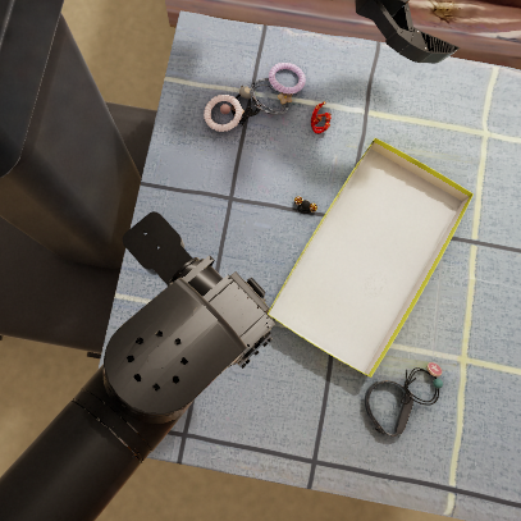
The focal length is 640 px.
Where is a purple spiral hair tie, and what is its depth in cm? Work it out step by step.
Position in the image: (298, 71)
Opposite edges: (269, 78), (304, 78)
Size in the image = 304 − 269 = 35 px
True size ≈ 5.2 cm
Depth = focal length × true size / size in the image = 640 × 5.2 / 35 = 95.1 cm
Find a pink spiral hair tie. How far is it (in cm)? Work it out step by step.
Position in the image: (211, 104)
Opposite edges: (204, 118), (240, 106)
Size in the image = √((240 − 204)² + (118 − 106)²) = 38 px
True size ≈ 5.3 cm
Depth = focal length × true size / size in the image = 640 × 5.3 / 38 = 89.3 cm
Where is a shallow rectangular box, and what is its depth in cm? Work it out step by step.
Position in the image: (371, 254)
Opposite edges: (318, 348), (424, 164)
Size in the image = √((424 − 318)² + (348 − 164)²) = 212 px
True size ≈ 29.3 cm
Depth = focal length × true size / size in the image = 640 × 29.3 / 212 = 88.5 cm
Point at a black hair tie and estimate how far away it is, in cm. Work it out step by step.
Position in the image: (438, 371)
Opposite edges: (404, 382), (442, 384)
Size in the image = √((442 − 404)² + (384 − 382)²) = 38 px
True size ≈ 5.1 cm
Depth = focal length × true size / size in the image = 640 × 5.1 / 38 = 85.9 cm
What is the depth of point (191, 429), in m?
0.822
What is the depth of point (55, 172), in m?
0.679
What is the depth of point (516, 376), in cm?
83.9
